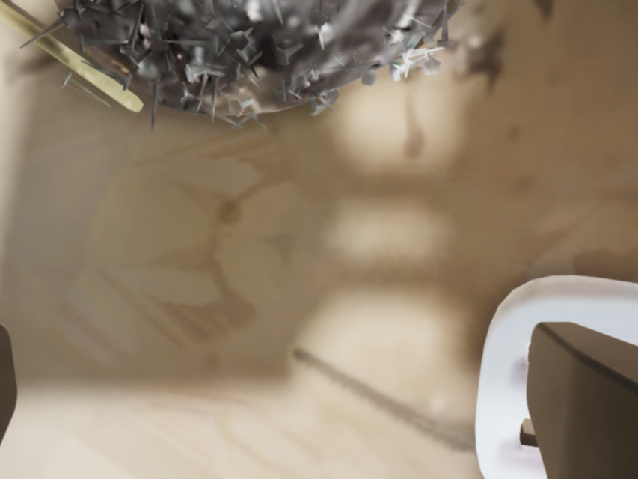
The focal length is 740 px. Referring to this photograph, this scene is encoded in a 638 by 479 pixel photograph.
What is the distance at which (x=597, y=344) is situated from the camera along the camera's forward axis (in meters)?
0.071

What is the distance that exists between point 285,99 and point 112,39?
0.110 feet

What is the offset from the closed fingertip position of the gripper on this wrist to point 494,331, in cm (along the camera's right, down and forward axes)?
(3.7, 0.2, 4.9)

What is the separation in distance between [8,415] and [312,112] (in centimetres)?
7.4

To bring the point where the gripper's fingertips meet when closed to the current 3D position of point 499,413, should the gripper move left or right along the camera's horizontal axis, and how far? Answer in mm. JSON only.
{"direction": "right", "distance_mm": 37}

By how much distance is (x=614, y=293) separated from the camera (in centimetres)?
13.3

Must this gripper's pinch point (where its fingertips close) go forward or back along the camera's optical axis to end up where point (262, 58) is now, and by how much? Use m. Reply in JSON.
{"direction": "forward", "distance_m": 0.043}

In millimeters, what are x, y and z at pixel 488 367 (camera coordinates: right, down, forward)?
(30, 23, 132)

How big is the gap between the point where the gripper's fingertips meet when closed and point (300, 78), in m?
0.061

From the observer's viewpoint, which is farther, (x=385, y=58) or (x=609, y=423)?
(x=385, y=58)

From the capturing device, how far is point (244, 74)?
12.9cm

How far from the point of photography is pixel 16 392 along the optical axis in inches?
3.33

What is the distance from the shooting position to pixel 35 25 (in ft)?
0.468

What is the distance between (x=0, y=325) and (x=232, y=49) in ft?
0.217

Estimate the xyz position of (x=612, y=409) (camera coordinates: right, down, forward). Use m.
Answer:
(0.025, 0.014, 0.062)

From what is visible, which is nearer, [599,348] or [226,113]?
[599,348]

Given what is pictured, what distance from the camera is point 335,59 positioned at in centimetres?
13.0

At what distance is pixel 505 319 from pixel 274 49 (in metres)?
0.063

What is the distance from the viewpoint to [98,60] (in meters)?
0.135

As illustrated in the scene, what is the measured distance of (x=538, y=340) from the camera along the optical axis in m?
0.080

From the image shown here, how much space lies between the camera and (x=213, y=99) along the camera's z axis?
129 mm

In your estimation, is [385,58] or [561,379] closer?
[561,379]

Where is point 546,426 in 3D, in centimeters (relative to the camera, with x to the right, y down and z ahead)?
(2.4, 2.0, 7.7)

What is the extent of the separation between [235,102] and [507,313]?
6.1cm
